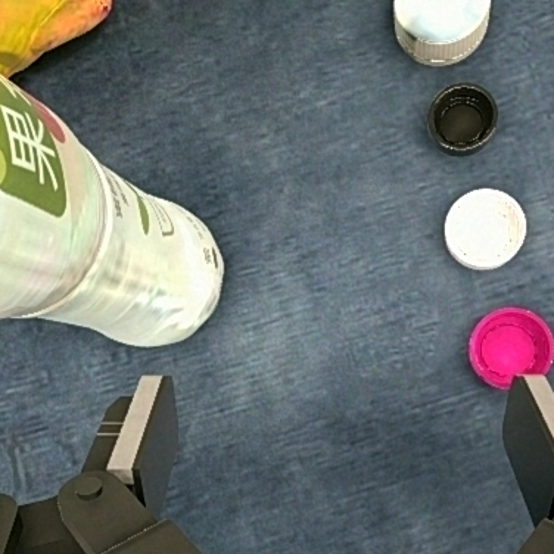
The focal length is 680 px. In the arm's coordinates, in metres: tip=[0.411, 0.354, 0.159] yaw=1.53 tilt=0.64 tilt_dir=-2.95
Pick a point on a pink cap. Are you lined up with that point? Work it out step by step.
Pink cap: at (513, 336)
Spot straight below the gripper: (374, 393)
Error right in the picture ≈ 0.059 m
Error up in the picture ≈ 0.024 m
Picture right, in the arm's axes = (cos(yaw), sin(yaw)) = (cos(1.53), sin(1.53)) = (0.041, 0.999)
Picture up, in the arm's axes = (-sin(yaw), cos(yaw)) = (-0.999, 0.041)
Move = error right * picture right + error up * picture up = 0.059 * (0.041, 0.999) + 0.024 * (-0.999, 0.041) = (-0.022, 0.060) m
Goal = tip + move = (0.411, 0.354) + (-0.022, 0.060) = (0.389, 0.414) m
Distance to move = sqrt((-0.022)^2 + 0.060^2) = 0.064 m
Lined up (within 0.02 m)? 0.064 >= 0.02, so no
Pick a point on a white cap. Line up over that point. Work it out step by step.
White cap: at (482, 223)
Spot straight below the gripper: (374, 393)
Error right in the picture ≈ 0.047 m
Error up in the picture ≈ 0.074 m
Picture right, in the arm's axes = (cos(yaw), sin(yaw)) = (cos(1.53), sin(1.53)) = (0.041, 0.999)
Picture up, in the arm's axes = (-sin(yaw), cos(yaw)) = (-0.999, 0.041)
Move = error right * picture right + error up * picture up = 0.047 * (0.041, 0.999) + 0.074 * (-0.999, 0.041) = (-0.072, 0.050) m
Goal = tip + move = (0.411, 0.354) + (-0.072, 0.050) = (0.339, 0.404) m
Distance to move = sqrt((-0.072)^2 + 0.050^2) = 0.088 m
Lined up before moving (within 0.02 m)? 0.088 >= 0.02, so no
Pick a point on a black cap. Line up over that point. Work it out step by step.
Black cap: at (467, 108)
Spot straight below the gripper: (374, 393)
Error right in the picture ≈ 0.042 m
Error up in the picture ≈ 0.125 m
Picture right, in the arm's axes = (cos(yaw), sin(yaw)) = (cos(1.53), sin(1.53)) = (0.041, 0.999)
Picture up, in the arm's axes = (-sin(yaw), cos(yaw)) = (-0.999, 0.041)
Move = error right * picture right + error up * picture up = 0.042 * (0.041, 0.999) + 0.125 * (-0.999, 0.041) = (-0.123, 0.047) m
Goal = tip + move = (0.411, 0.354) + (-0.123, 0.047) = (0.288, 0.401) m
Distance to move = sqrt((-0.123)^2 + 0.047^2) = 0.132 m
Lined up before moving (within 0.02 m)? 0.132 >= 0.02, so no
